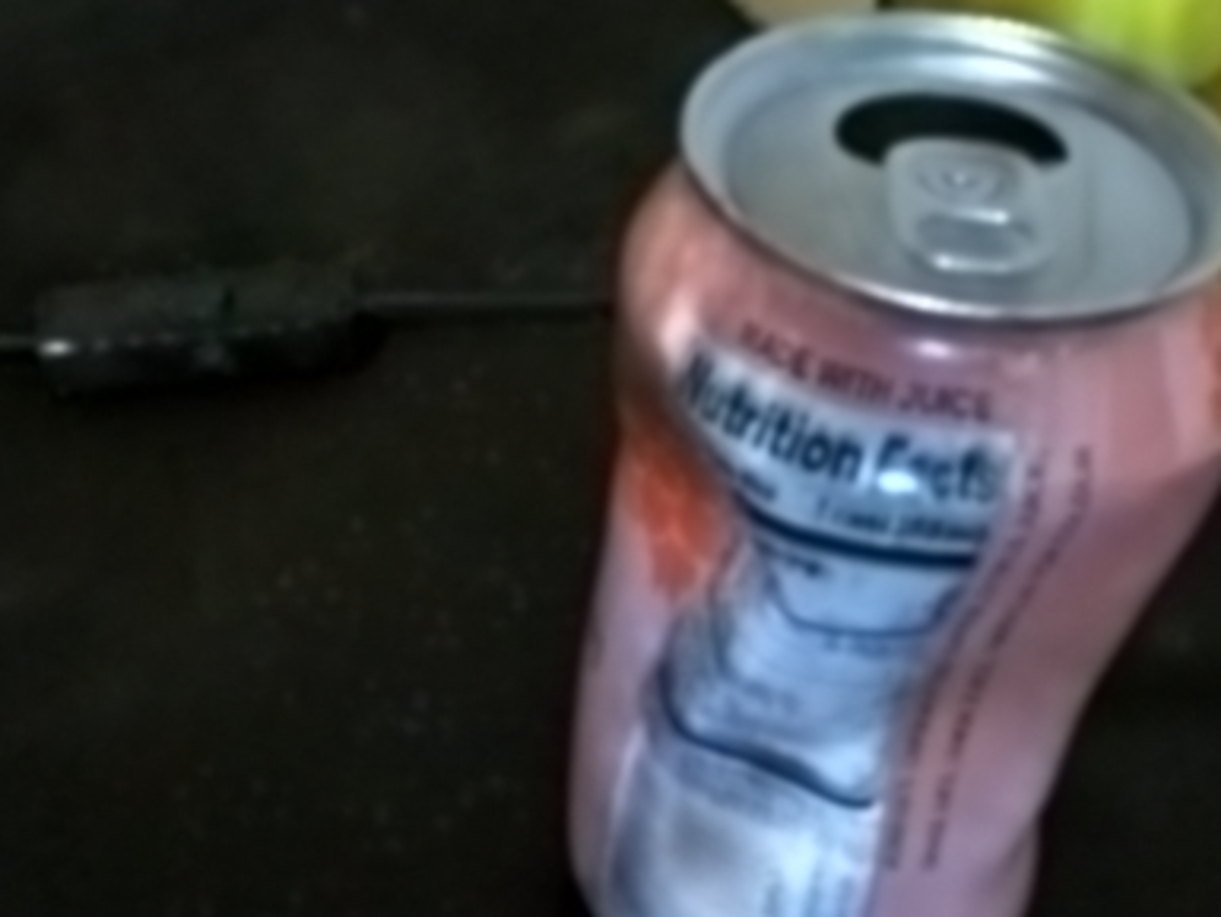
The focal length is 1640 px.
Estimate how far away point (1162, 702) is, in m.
0.264
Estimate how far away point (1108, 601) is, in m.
0.161
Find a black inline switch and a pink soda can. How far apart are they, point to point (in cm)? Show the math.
Black inline switch: at (137, 318), depth ≈ 30.6 cm
Pink soda can: at (807, 683), depth ≈ 16.0 cm
Difference across the image ≈ 12.6 cm
Depth difference = 30.6 - 16.0 = 14.6 cm
Total distance = √(difference across the image² + depth difference²) = √(12.6² + 14.6²) = 19.3 cm
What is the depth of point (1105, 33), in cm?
20.1
